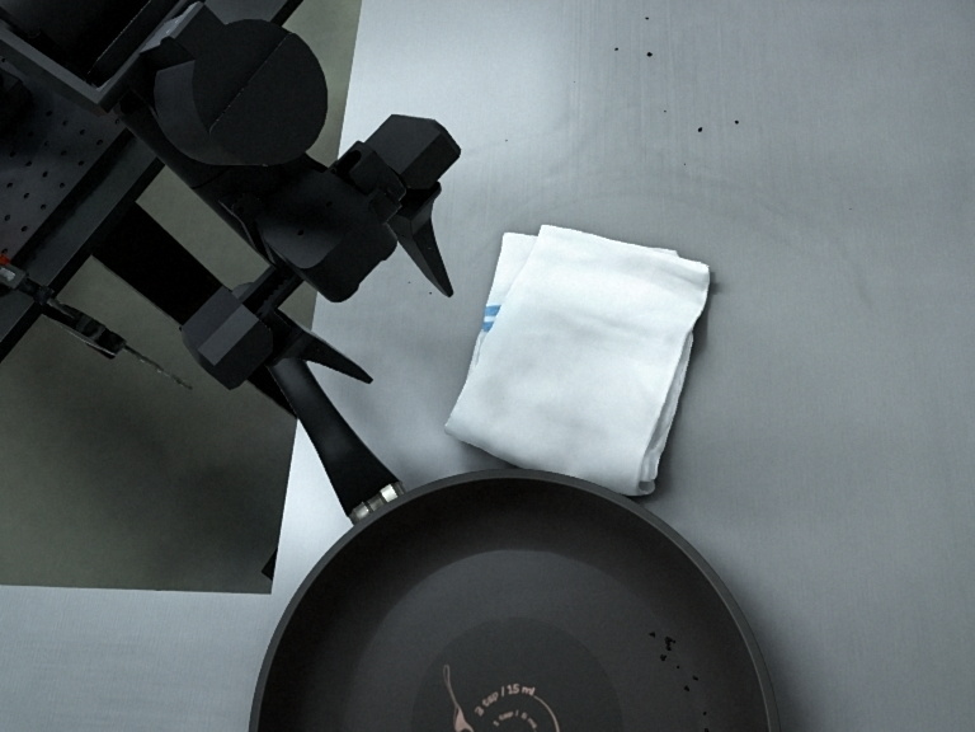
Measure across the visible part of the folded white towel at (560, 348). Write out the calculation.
True size ~ 15.7 cm
Opposite edges: (482, 327), (682, 382)
Size in pixels = sqrt((682 - 482)**2 + (382 - 327)**2) = 207 px
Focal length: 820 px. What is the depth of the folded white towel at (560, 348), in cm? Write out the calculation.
Depth = focal length * true size / size in pixels = 820 * 15.7 / 207 = 62.2 cm
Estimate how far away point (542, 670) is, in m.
0.537
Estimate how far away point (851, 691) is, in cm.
49.9
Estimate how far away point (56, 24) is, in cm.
35.1
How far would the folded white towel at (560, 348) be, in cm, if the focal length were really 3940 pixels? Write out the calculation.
Depth = focal length * true size / size in pixels = 3940 * 15.7 / 207 = 298.8 cm
